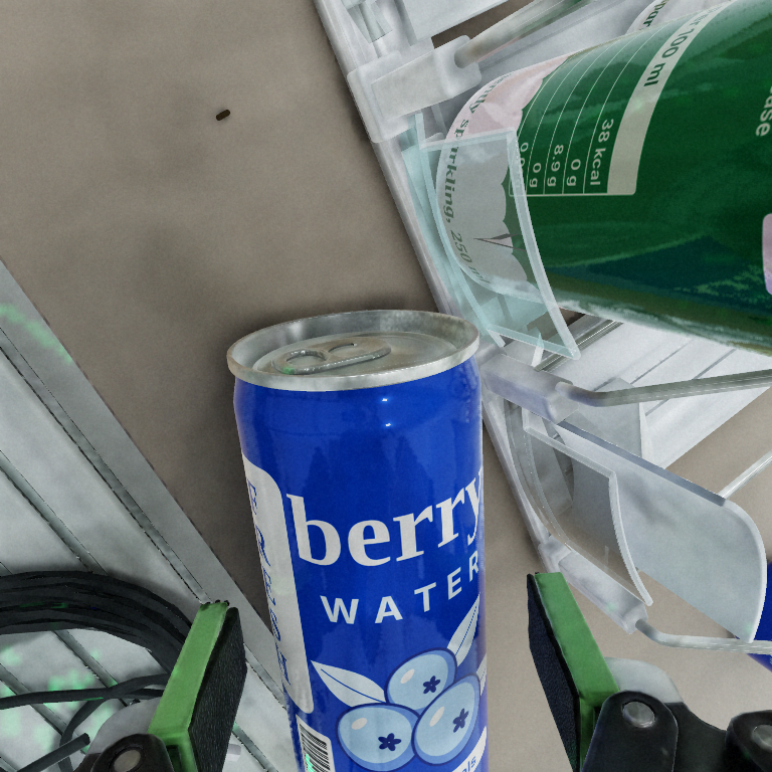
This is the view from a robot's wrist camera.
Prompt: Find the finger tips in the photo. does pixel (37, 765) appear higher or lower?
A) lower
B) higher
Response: A)

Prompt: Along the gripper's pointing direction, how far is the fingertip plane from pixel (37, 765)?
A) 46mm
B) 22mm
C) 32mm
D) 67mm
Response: A)

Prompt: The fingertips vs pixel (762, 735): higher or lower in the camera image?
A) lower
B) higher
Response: B)

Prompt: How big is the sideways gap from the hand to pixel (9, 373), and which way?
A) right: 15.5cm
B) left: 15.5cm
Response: B)

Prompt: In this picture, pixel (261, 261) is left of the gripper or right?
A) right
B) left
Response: B)

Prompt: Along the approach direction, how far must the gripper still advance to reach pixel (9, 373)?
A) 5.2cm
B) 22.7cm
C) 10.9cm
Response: C)

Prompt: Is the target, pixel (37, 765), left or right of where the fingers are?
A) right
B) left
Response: B)

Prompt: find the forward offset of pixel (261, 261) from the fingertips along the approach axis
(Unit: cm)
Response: 1.0cm

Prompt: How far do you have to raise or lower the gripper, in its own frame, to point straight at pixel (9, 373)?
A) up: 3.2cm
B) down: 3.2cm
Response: A)

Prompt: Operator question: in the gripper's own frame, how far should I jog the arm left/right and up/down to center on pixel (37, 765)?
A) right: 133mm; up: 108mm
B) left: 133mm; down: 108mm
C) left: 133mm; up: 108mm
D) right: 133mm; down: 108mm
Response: B)

